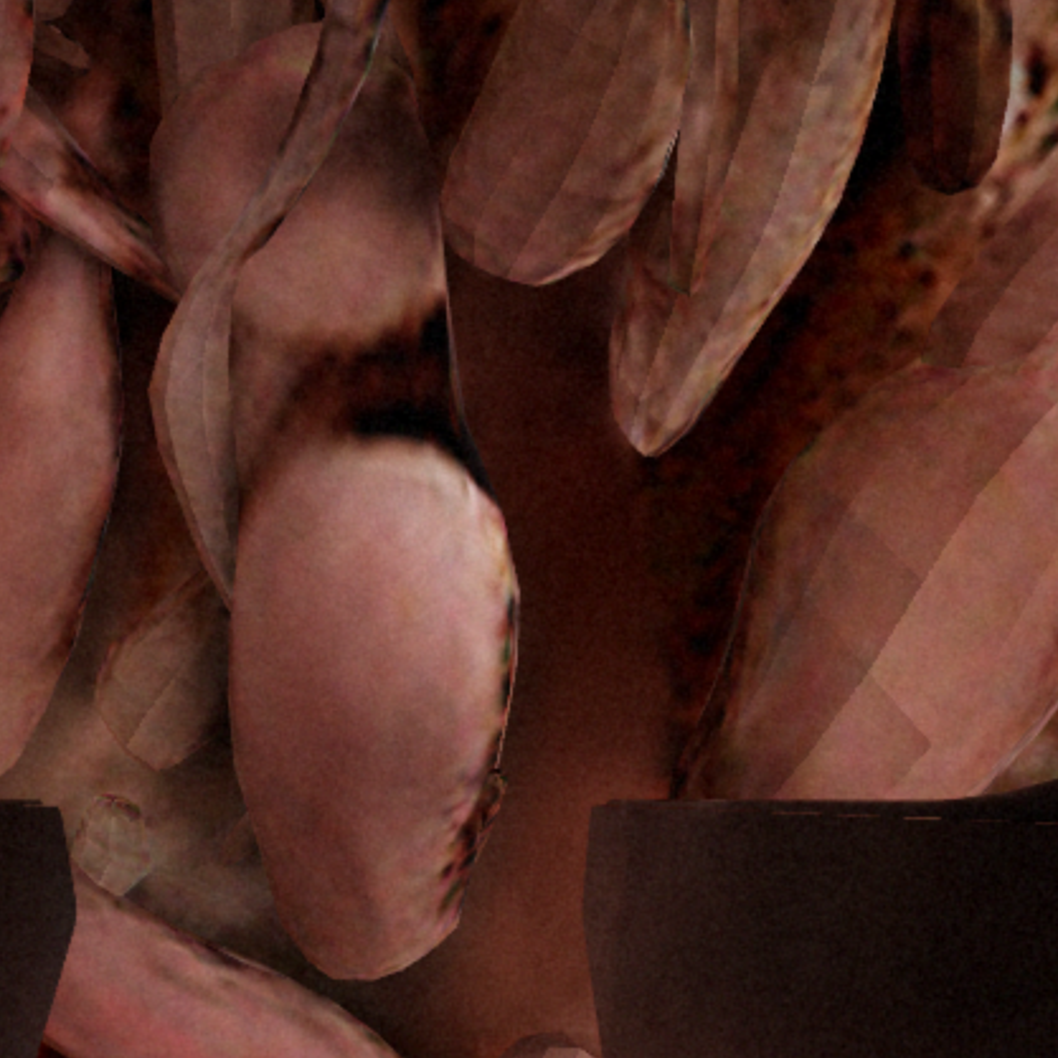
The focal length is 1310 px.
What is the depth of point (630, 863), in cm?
8.0
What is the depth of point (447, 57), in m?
0.109
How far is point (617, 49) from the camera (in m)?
0.080
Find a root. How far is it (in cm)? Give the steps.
Position in the image: (366, 762)
Edges: (239, 512), (502, 512)
Size in pixels = 502 − 239 = 263 px
Real size ≈ 2.2 cm
Distance = focal length × real size ÷ size in pixels = 1310 × 2.2 ÷ 263 = 11.0 cm
